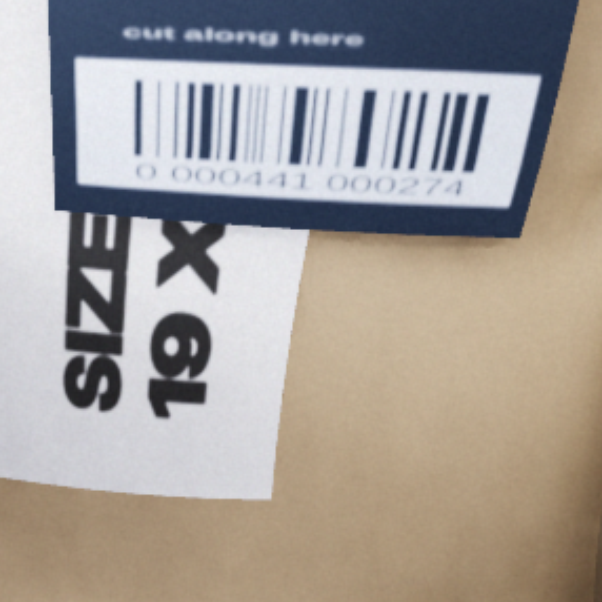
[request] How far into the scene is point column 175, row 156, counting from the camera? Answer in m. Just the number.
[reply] 0.070
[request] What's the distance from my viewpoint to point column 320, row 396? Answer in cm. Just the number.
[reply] 8.0
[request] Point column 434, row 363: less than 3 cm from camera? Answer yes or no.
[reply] no
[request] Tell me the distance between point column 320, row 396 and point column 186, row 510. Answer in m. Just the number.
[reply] 0.016
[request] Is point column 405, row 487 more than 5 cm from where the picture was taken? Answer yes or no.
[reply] yes
